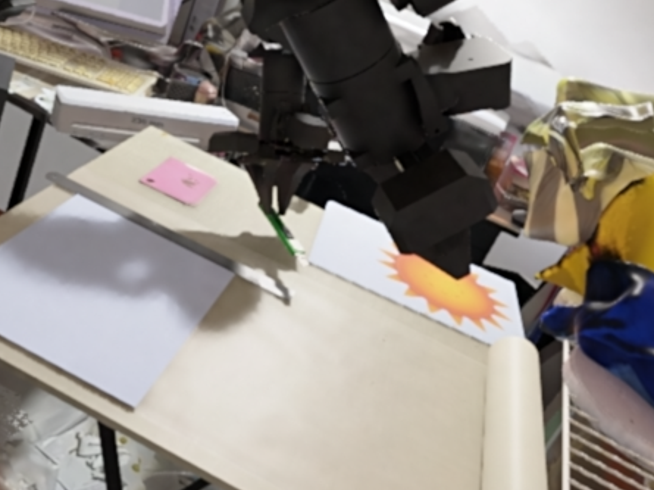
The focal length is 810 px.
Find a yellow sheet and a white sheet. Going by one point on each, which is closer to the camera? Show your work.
Yellow sheet: at (638, 218), depth ≈ 94.2 cm
White sheet: at (133, 315), depth ≈ 81.7 cm
Compare the depths: 81.7 < 94.2
Closer: white sheet
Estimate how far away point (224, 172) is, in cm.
121.4
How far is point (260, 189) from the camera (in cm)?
104.2
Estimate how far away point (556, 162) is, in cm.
120.4
